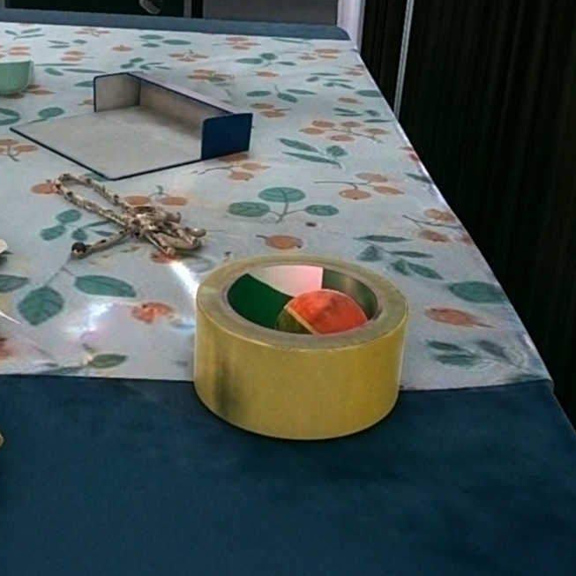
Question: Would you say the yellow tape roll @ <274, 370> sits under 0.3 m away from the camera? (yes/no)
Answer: No

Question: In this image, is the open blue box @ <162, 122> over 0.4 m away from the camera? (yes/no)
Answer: Yes

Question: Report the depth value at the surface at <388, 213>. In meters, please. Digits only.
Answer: 0.708

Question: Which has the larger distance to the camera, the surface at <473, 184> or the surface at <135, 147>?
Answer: surface at <473, 184>

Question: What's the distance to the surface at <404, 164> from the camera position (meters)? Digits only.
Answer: 0.813

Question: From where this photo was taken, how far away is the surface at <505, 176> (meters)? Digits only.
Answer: 1.144

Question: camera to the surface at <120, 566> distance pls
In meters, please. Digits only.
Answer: 0.365

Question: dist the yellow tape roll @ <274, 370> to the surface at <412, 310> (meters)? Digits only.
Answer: 0.163

